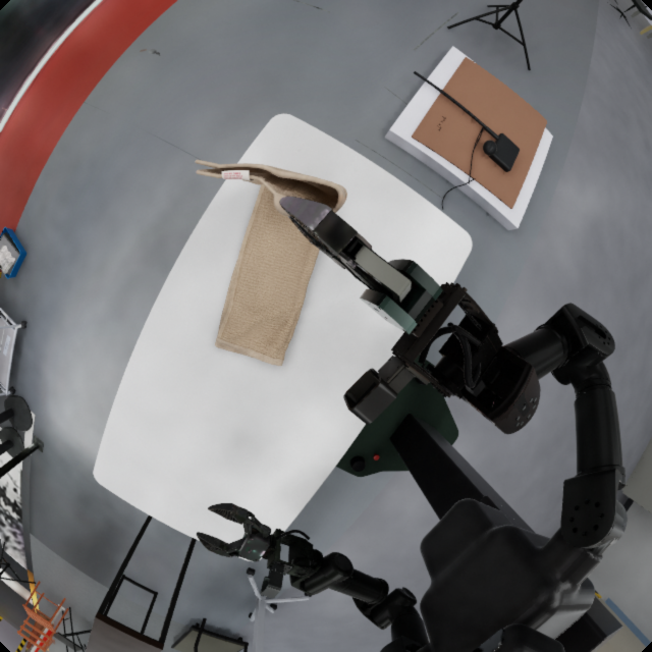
Input: depth from camera for the black stand @ (503,145)
Measure in m.
Output: Maybe 1.31 m.
Input: The long beige towel @ (246,324) or the brown board @ (526,132): which one is farther away from the camera?
Output: The brown board.
Input: Estimate the camera's range to the white box @ (495,209). Measure in m.
Output: Estimated at 1.43 m.
Input: does pixel (448,432) sit further than 0.77 m away from the lens
Yes or no?
Output: yes
Input: Does pixel (481,261) sit beyond the 1 m mark from the camera? Yes or no?
Output: yes
Input: ok so pixel (127,152) and pixel (253,443), which one is further away from the camera in this shot
Output: That's pixel (127,152).
